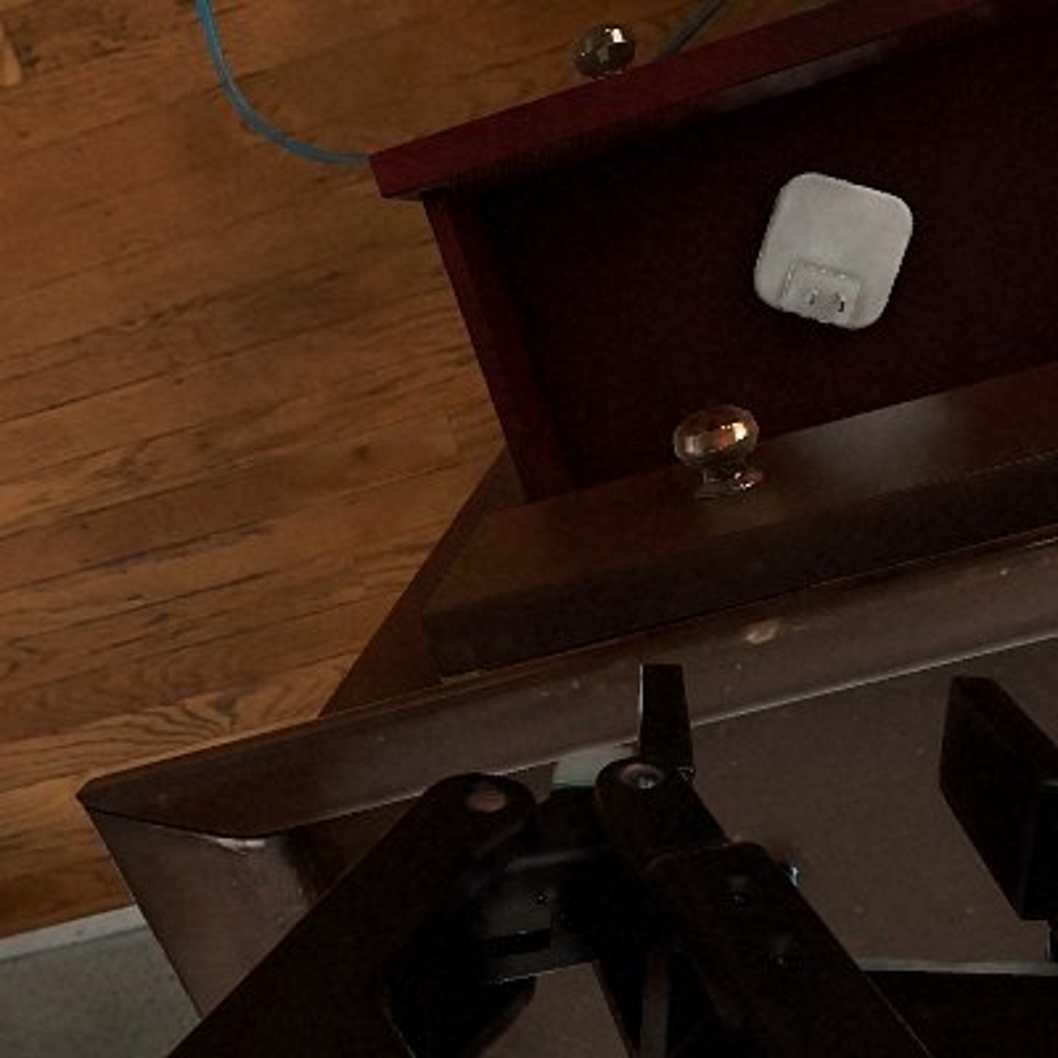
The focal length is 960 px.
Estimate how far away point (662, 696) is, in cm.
14.8
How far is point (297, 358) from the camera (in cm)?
88.0
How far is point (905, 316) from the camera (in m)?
0.445
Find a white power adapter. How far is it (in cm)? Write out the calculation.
Position in the image: (805, 247)
Edges: (812, 319), (853, 182)
Apparent size = √((853 − 812)² + (319 − 182)²) = 143 px
Real size ≈ 5.9 cm
Distance = focal length × real size / apparent size = 960 × 5.9 / 143 = 39.6 cm
